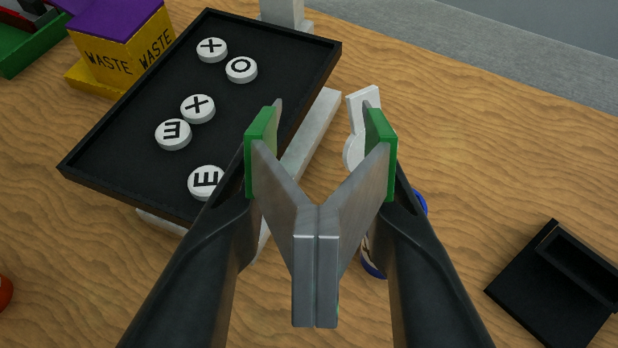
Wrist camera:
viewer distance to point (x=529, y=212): 25 centimetres.
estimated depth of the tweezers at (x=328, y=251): 3 centimetres.
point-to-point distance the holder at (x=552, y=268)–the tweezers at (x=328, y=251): 23 centimetres.
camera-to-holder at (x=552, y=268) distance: 22 centimetres.
